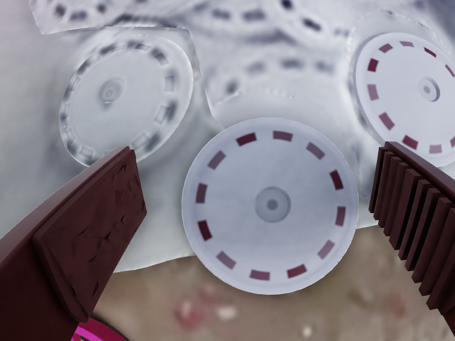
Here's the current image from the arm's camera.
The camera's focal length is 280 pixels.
> To grasp the white disc at (x=239, y=211), what opening width is needed in centimetres? No need to be exact.
5
